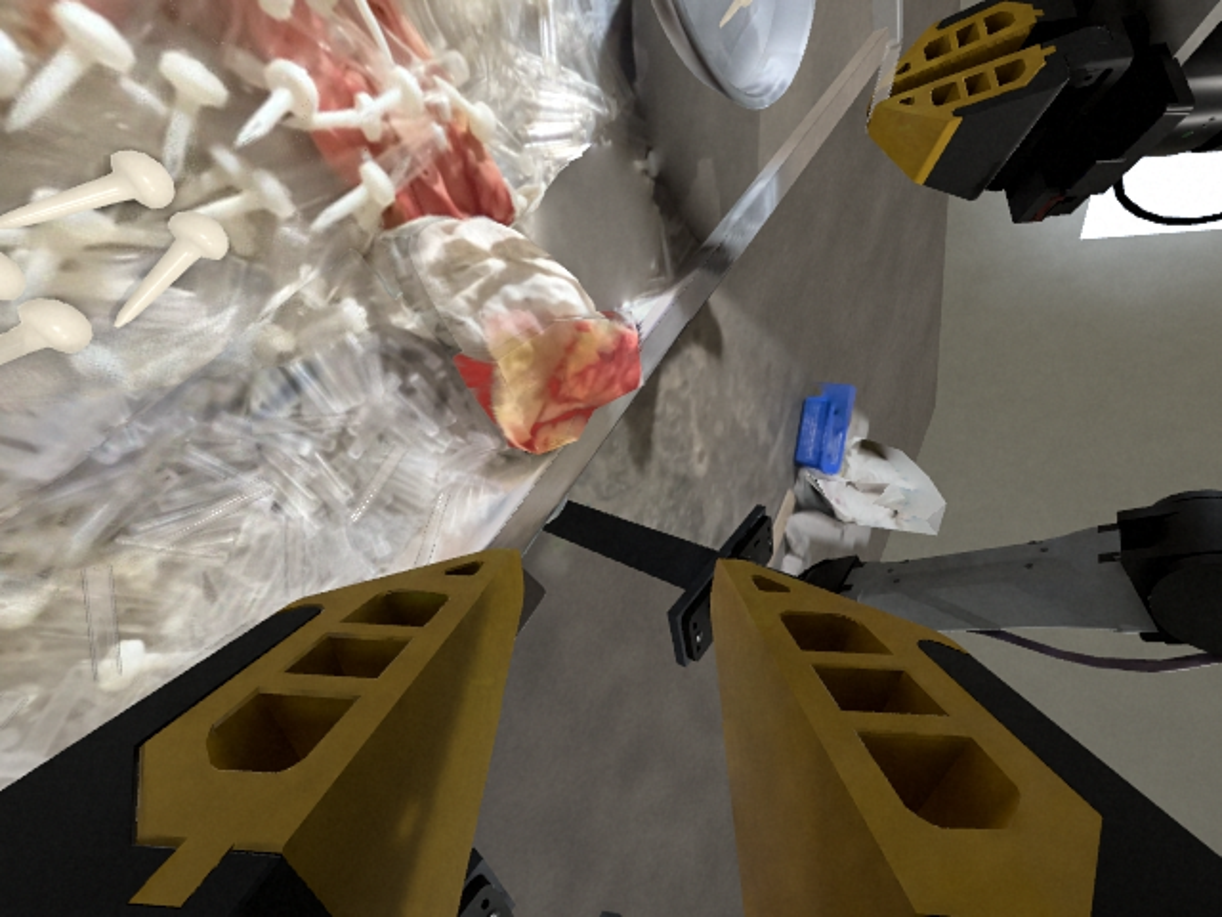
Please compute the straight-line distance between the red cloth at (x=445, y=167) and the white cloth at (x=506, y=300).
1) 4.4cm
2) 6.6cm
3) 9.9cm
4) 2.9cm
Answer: 2)
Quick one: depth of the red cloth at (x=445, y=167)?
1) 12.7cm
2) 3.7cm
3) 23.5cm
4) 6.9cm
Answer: 3)
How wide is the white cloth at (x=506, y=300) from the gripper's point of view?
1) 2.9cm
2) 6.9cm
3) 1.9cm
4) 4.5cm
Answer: 2)
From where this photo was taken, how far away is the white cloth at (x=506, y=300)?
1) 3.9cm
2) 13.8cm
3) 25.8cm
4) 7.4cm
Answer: 3)
